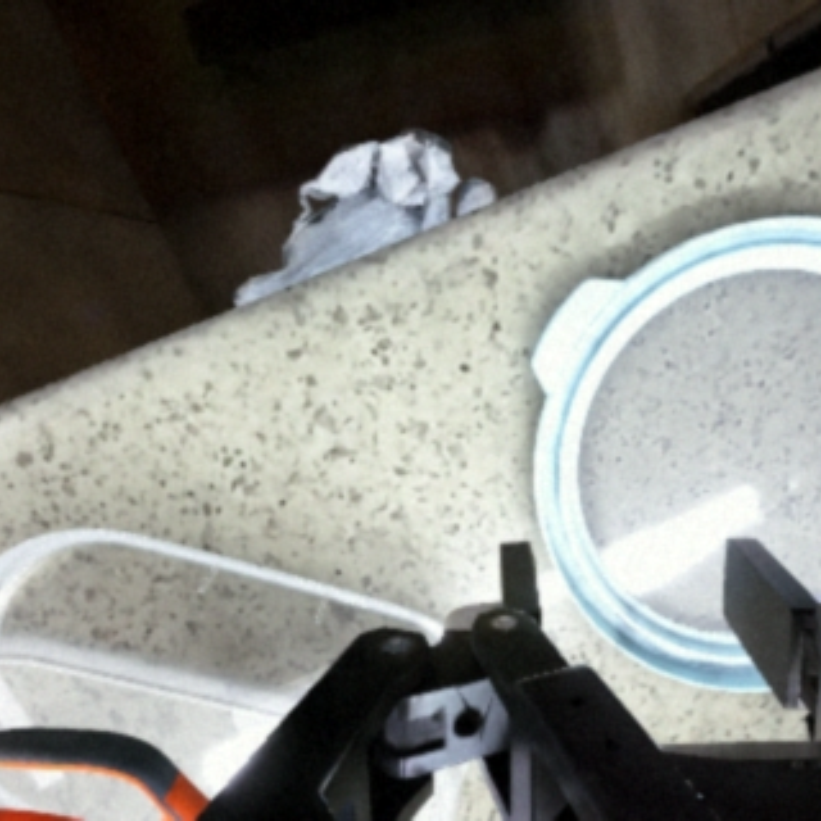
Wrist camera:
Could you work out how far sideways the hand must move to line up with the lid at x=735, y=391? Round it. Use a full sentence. The TCP must translate sideways to align with the lid at x=735, y=391, by 6 centimeters to the right.
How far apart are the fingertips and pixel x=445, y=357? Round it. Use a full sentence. The gap between the jaw tips and pixel x=445, y=357 is about 11 centimeters.
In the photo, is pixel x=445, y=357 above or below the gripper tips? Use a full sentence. Pixel x=445, y=357 appears above the gripper tips in the photo.
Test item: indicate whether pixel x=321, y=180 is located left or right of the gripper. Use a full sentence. Measured against the claw, pixel x=321, y=180 lies left.
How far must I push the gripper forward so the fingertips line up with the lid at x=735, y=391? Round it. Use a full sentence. The axial distance from the jaws to the lid at x=735, y=391 is 10 centimeters.
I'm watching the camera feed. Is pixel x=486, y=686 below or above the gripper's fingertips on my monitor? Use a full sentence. In the frame, pixel x=486, y=686 is below the gripper's fingertips.
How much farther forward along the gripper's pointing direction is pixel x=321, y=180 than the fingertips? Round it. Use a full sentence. Projected onto the approach axis, the distance from the fingertips to pixel x=321, y=180 comes to 20 centimeters.
